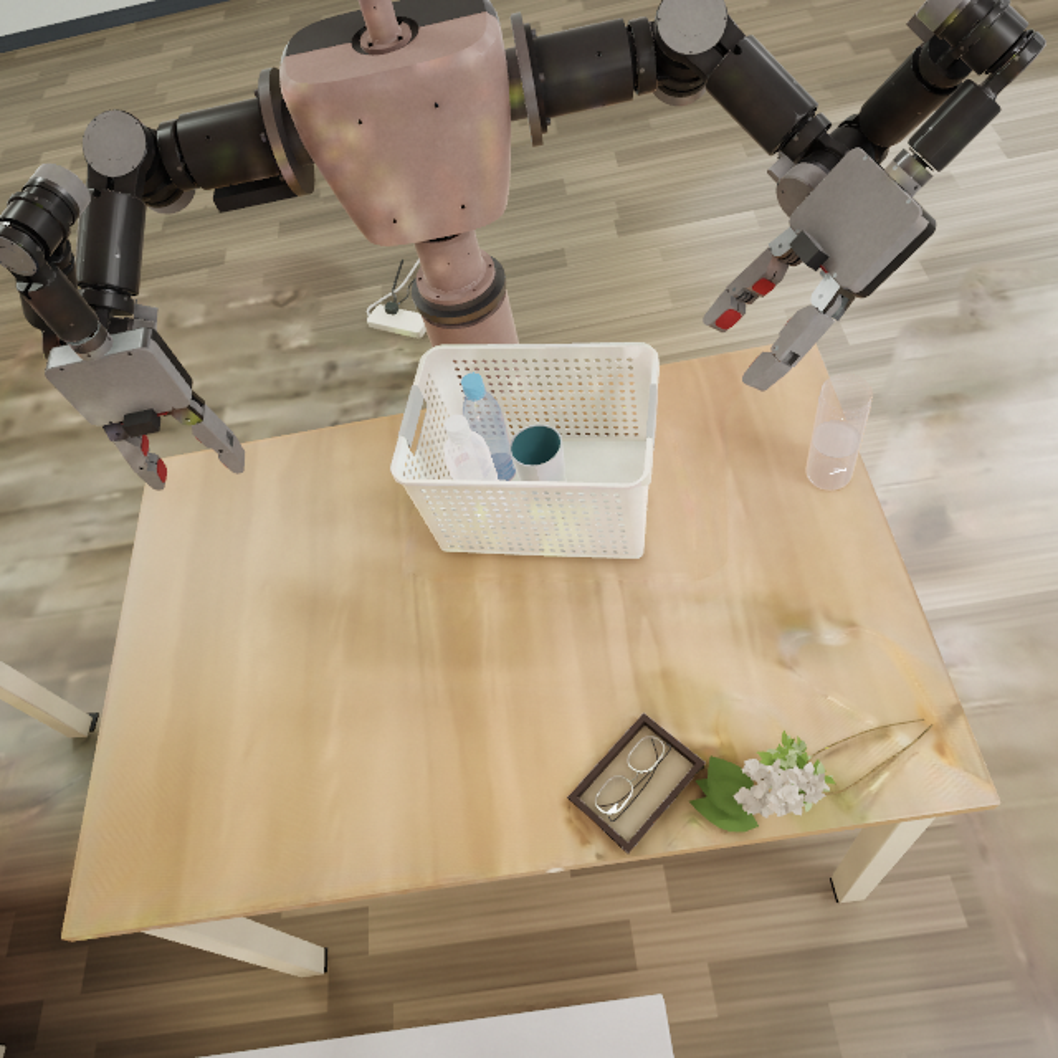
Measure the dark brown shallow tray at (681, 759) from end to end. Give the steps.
Actual size ≈ 14.9 cm
Edge pixels: (597, 826), (674, 737)
Size in pixels = sqrt((674 - 597)^2 + (826 - 737)^2) = 118 px
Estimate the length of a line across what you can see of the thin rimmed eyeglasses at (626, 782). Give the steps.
Actual size ≈ 11.7 cm
Edge pixels: (602, 813), (660, 740)
Size in pixels = sqrt((660 - 602)^2 + (813 - 740)^2) = 93 px
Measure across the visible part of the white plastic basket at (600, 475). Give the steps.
Actual size ≈ 35.9 cm
Edge pixels: (396, 441), (652, 451)
Size in pixels = sqrt((652 - 396)^2 + (451 - 441)^2) = 256 px
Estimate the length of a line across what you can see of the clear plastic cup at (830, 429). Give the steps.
Actual size ≈ 6.8 cm
Edge pixels: (813, 425), (862, 437)
Size in pixels = sqrt((862 - 813)^2 + (437 - 425)^2) = 50 px
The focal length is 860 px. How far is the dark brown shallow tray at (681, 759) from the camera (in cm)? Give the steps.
Depth = focal length * actual size / size in pixels = 860 * 14.9 / 118 = 108.6 cm
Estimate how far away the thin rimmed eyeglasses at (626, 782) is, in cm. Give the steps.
Depth = focal length * actual size / size in pixels = 860 * 11.7 / 93 = 108.2 cm
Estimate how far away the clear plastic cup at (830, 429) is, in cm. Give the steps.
Depth = focal length * actual size / size in pixels = 860 * 6.8 / 50 = 117.0 cm
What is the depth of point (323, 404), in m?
2.60
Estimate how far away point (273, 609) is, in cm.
133.5
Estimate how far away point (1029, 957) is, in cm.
155.5
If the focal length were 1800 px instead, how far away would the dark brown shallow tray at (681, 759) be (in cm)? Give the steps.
Depth = focal length * actual size / size in pixels = 1800 * 14.9 / 118 = 227.3 cm
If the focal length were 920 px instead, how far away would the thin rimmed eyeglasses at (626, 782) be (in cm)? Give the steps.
Depth = focal length * actual size / size in pixels = 920 * 11.7 / 93 = 115.7 cm
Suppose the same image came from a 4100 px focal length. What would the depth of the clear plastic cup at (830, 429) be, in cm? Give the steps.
Depth = focal length * actual size / size in pixels = 4100 * 6.8 / 50 = 557.6 cm
